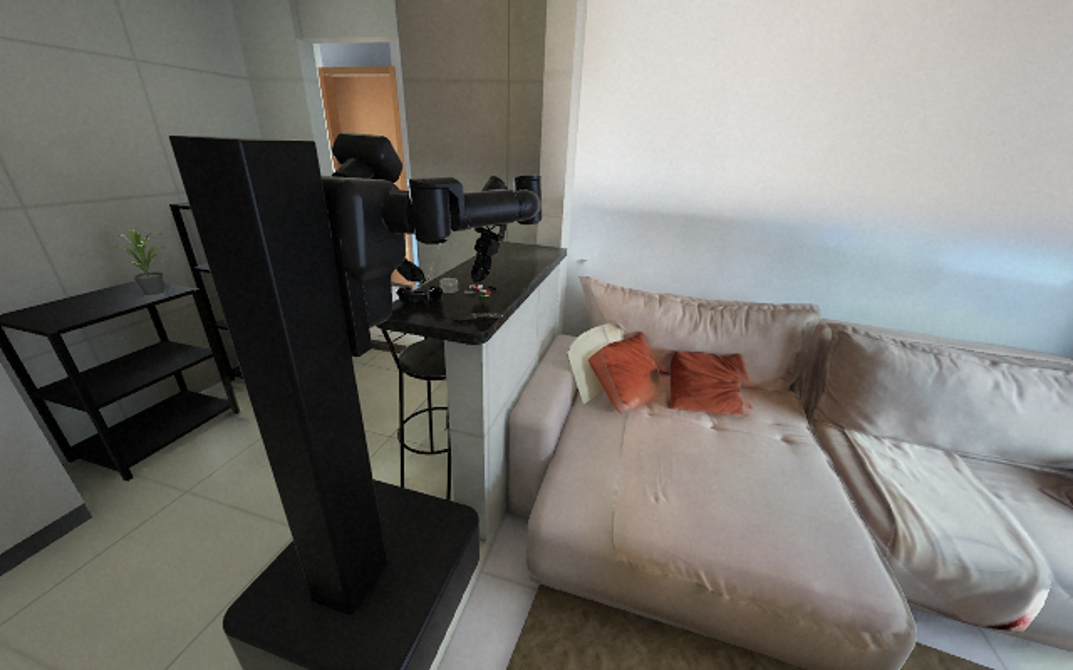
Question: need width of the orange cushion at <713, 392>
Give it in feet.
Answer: 1.2 feet

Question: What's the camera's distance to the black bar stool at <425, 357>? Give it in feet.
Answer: 5.7 feet

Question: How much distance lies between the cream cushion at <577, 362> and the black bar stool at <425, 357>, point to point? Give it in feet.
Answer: 2.5 feet

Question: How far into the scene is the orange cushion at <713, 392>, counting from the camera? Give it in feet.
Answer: 7.0 feet

